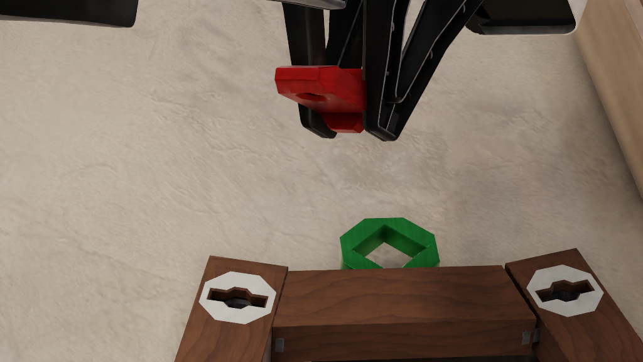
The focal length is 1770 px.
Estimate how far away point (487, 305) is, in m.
0.562
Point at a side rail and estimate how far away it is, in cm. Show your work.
Pixel: (232, 332)
Edges: (192, 306), (273, 322)
Apparent size = √((273 − 192)² + (322 − 306)²) = 83 px
Real size ≈ 2.6 cm
Depth = focal length × real size / apparent size = 1770 × 2.6 / 83 = 55.4 cm
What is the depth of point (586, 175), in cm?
65.5
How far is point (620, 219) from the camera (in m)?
0.636
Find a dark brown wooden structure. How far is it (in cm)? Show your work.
Pixel: (495, 309)
Edges: (282, 291), (514, 284)
Apparent size = √((514 − 282)² + (291 − 284)²) = 232 px
Real size ≈ 7.5 cm
Depth = focal length × real size / apparent size = 1770 × 7.5 / 232 = 57.2 cm
